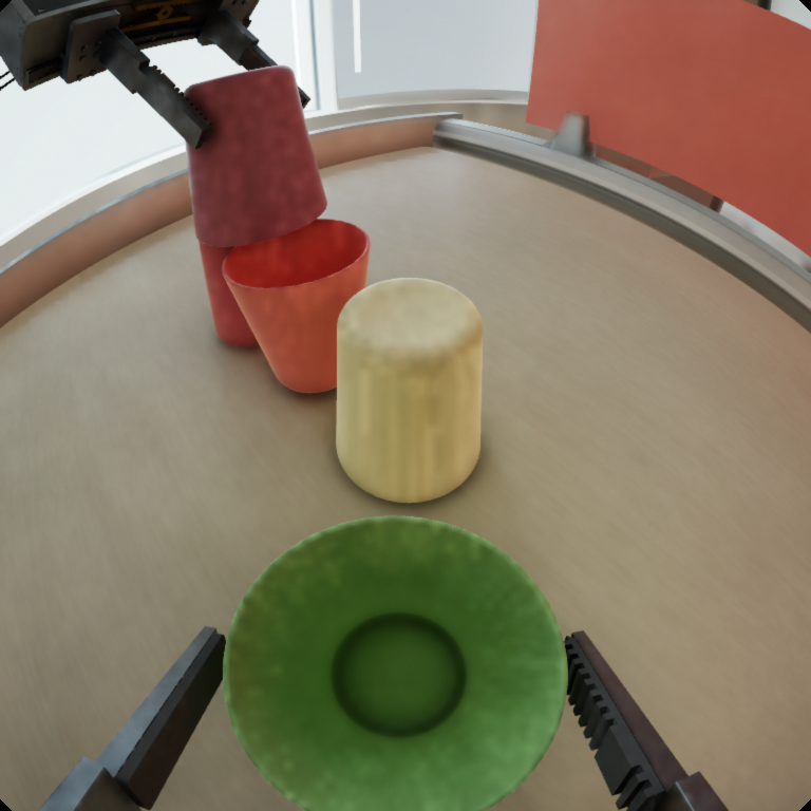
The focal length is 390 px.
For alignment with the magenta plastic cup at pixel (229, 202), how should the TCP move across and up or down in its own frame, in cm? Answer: left 7.8; up 15.5
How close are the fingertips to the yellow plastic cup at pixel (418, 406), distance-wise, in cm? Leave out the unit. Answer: 8.7
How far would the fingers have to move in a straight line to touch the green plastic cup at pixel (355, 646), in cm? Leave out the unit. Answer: 6.1
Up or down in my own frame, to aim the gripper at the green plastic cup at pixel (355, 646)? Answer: down
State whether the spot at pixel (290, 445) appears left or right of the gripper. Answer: left
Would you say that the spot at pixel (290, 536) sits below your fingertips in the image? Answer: no
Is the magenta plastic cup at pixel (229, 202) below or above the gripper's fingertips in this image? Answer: above
